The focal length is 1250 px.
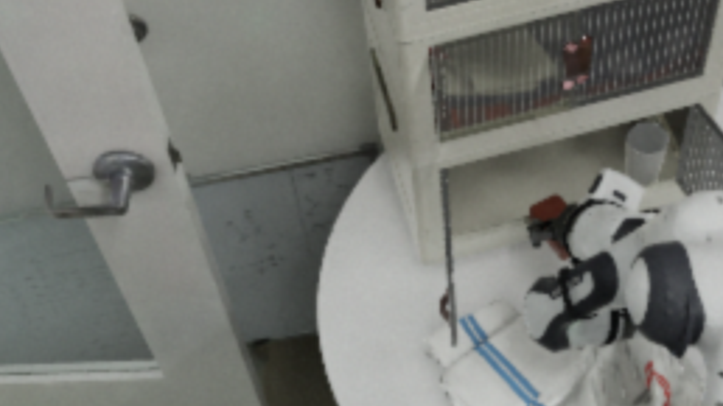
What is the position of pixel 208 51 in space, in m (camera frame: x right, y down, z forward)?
(-0.254, -0.251, 2.092)

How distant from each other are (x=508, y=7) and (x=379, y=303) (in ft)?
1.962

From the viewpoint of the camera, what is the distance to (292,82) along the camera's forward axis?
2182mm

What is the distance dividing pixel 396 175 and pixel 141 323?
55.1 centimetres

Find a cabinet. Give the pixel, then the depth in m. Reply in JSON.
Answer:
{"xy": [525, 99], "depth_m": 1.738}

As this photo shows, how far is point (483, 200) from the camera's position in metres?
2.066

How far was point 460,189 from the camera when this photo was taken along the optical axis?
2083mm

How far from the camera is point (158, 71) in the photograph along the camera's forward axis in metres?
2.114

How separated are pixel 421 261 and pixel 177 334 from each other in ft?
1.710

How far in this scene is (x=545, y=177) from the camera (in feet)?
6.824

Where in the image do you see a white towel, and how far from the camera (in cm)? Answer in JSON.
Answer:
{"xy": [517, 385], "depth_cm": 182.2}

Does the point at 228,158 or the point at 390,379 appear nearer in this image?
the point at 390,379

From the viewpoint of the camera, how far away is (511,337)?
6.125 feet

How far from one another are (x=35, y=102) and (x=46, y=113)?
26 mm

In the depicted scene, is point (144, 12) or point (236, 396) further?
point (236, 396)

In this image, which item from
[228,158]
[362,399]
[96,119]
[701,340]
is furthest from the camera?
[228,158]

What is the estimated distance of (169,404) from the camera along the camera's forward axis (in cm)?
250.6

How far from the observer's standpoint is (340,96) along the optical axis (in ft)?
7.311

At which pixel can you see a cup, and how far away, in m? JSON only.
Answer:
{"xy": [645, 158], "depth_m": 1.971}

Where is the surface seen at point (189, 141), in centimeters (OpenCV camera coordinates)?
(-31.2, -11.1, 227.3)
